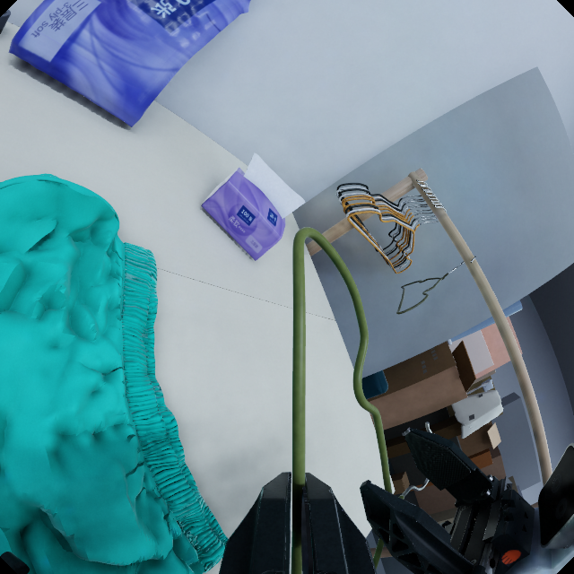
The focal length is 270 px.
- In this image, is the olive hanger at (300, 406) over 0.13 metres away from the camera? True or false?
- false
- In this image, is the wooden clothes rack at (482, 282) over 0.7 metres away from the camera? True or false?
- false
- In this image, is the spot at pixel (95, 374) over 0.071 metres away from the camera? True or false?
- true
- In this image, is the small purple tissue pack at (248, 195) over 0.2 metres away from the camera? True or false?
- true
